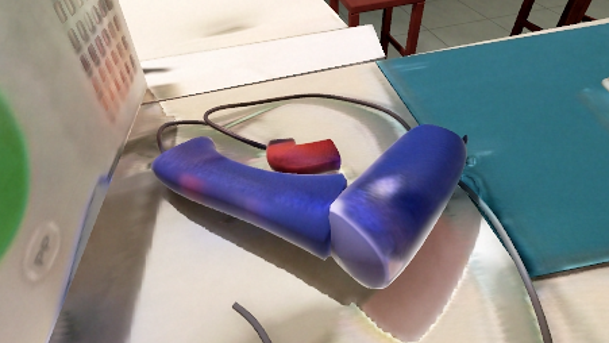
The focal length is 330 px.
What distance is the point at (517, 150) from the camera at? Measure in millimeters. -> Around 218 mm.
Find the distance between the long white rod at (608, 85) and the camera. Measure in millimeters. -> 252 mm from the camera.
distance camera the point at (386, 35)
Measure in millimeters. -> 1538 mm, roughly.
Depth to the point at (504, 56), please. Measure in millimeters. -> That's 300 mm.
